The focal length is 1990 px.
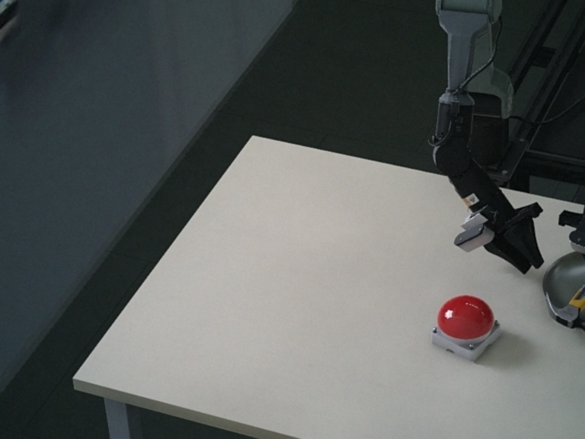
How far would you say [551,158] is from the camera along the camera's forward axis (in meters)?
3.582

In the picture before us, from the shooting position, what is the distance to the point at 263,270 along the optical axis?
335.3cm

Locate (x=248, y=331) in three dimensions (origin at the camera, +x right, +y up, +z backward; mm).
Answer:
(-71, -182, -3232)

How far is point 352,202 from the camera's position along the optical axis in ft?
11.446

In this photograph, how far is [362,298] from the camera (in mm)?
3283

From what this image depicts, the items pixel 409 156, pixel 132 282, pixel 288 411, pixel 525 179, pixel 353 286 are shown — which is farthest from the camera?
pixel 409 156

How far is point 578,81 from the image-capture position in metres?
3.759

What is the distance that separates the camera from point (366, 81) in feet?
16.788

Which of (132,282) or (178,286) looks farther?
(132,282)

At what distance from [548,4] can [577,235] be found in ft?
3.077

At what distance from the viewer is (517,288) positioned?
328.2 cm

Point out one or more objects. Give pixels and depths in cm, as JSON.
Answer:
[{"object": "thin dark cable", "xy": [563, 113], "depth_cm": 365.8}, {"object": "red button", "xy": [472, 316], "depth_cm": 312.9}]

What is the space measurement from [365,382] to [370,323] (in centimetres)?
14.0

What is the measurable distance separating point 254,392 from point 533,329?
46.3 cm

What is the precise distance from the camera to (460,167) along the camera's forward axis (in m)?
3.209

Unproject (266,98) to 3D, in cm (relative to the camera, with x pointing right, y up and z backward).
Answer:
(-6.5, 30.8, -507.8)

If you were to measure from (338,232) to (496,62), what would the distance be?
1837mm

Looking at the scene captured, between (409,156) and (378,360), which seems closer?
(378,360)
